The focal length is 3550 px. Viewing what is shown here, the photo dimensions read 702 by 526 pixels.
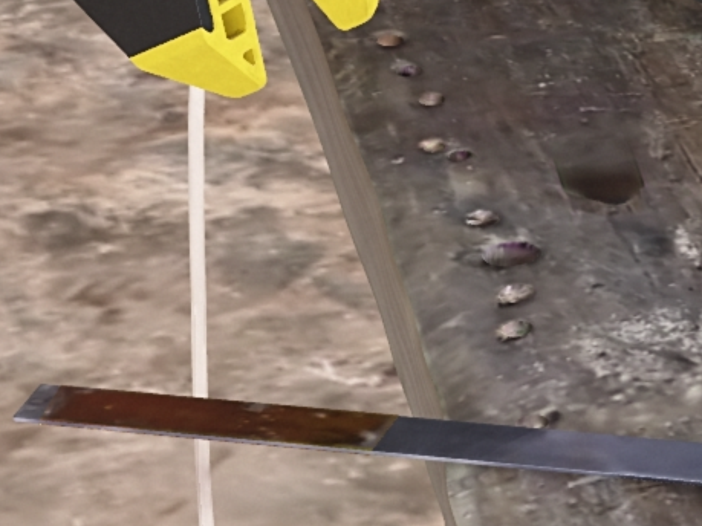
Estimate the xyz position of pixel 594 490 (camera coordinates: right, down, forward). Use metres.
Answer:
(0.083, 0.077, 1.211)

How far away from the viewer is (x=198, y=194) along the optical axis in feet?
5.500

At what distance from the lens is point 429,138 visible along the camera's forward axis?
1.465 meters

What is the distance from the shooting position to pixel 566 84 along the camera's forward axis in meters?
1.506

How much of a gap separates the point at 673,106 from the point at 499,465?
0.300 metres

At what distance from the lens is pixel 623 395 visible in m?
1.267

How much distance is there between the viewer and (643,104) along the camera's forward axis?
148.4 centimetres

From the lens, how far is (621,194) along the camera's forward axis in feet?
4.627

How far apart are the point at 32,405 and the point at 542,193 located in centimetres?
24.1

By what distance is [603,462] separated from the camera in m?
1.220

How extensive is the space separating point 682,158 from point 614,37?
0.125 metres

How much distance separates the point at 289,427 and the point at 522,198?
19.4 centimetres

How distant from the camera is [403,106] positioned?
4.903ft

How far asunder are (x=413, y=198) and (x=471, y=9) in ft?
0.610

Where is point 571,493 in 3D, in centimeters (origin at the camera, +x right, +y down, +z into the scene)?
(7.5, 7.8, 121.0)

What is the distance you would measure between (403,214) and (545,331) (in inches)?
4.59

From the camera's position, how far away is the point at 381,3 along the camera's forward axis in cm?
159.0

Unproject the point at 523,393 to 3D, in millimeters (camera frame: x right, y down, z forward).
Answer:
(62, 47, 1275)
